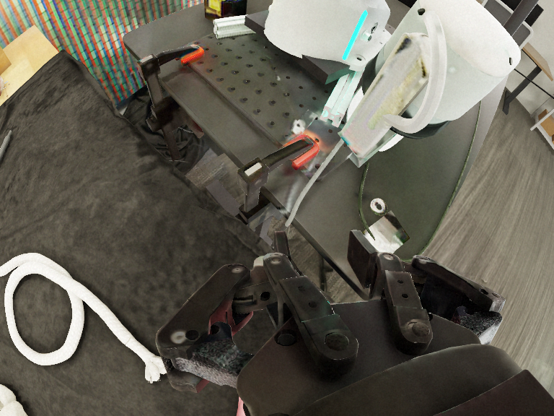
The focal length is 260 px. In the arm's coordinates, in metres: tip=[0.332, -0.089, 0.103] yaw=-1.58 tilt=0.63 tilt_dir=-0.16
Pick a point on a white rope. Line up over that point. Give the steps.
White rope: pixel (38, 263)
Spot straight below the gripper: (289, 268)
Error right in the picture ≈ -0.278 m
Error up in the picture ≈ -0.015 m
Picture right, in the arm's axes = (cos(yaw), sin(yaw)) = (cos(-1.58), sin(-1.58)) = (-0.009, -1.000)
Picture up, in the arm's axes = (-sin(yaw), cos(yaw)) = (1.000, -0.009)
Move = error right × picture right + error up × picture up = -0.278 × (-0.009, -1.000) + (-0.015) × (1.000, -0.009) = (-0.012, 0.278) m
Goal = tip + move = (0.332, -0.089) + (-0.012, 0.278) = (0.320, 0.189) m
Distance to move = √((-0.012)² + 0.278²) = 0.278 m
Lined up before the move (within 0.02 m)? 0.278 ≥ 0.02, so no
